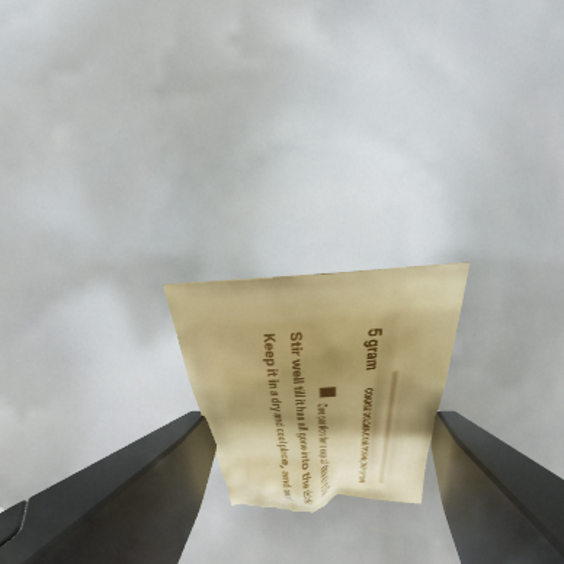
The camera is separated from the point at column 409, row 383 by 7.4 centimeters.
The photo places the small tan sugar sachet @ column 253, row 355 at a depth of 7.3 centimeters.
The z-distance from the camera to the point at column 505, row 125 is 9.9 centimeters.
